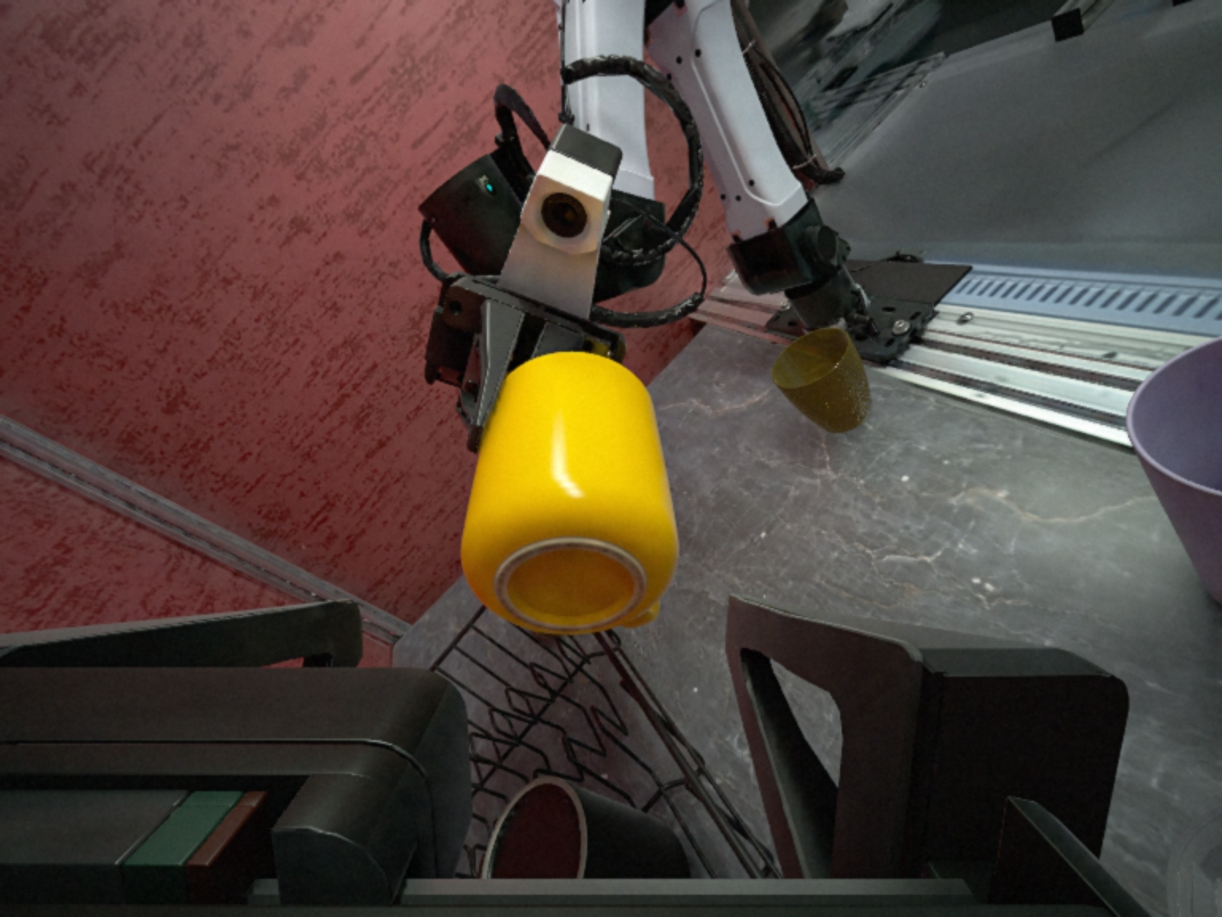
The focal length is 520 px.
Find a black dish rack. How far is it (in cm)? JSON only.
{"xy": [721, 822], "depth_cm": 23.6}
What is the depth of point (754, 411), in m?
0.597
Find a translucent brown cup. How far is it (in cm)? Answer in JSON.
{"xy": [828, 378], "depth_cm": 43.7}
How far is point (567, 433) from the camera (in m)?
0.184
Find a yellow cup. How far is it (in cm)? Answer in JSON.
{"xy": [589, 486], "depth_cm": 16.6}
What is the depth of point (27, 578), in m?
0.525
